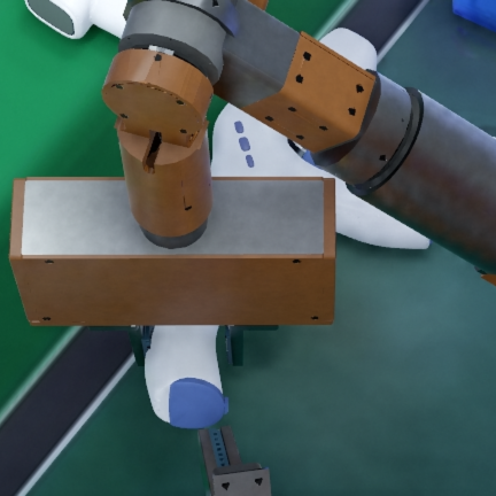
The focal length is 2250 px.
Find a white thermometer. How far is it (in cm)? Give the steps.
Location: (184, 384)
Opposite edges: (145, 379), (219, 374)
Size in pixels = sqrt((219 - 145)^2 + (379 - 374)^2) = 74 px
Real size: about 3.9 cm
Distance = focal length * real size / size in pixels = 2250 * 3.9 / 74 = 118.6 cm
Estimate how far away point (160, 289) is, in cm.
111.9
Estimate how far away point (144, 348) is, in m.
1.22
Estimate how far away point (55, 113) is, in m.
1.46
